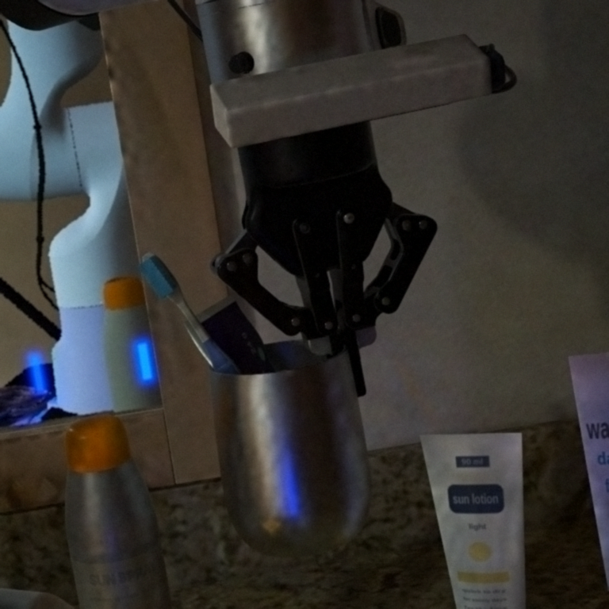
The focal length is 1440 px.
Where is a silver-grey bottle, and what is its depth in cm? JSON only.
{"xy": [127, 539], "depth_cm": 81.3}
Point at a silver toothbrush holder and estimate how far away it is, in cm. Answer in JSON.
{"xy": [319, 456], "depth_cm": 78.0}
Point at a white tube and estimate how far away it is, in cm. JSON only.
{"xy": [469, 530], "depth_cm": 82.1}
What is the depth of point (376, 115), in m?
0.705
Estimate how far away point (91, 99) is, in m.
1.025
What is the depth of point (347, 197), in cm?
79.5
